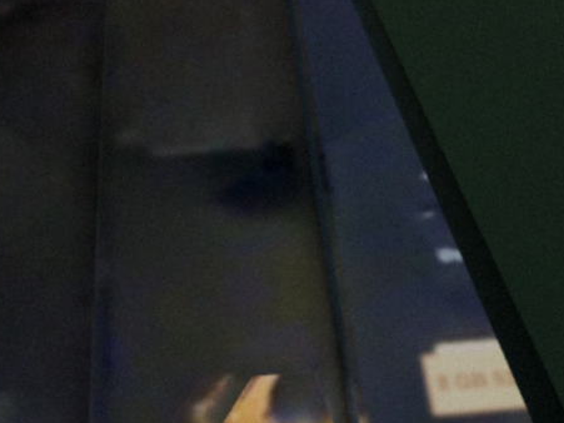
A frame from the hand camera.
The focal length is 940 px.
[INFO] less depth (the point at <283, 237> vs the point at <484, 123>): point at <484, 123>
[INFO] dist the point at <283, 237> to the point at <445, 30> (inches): 3
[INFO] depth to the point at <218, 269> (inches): 8
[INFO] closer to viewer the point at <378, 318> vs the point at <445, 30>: point at <445, 30>
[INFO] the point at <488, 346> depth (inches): 7
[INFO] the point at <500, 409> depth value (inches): 7
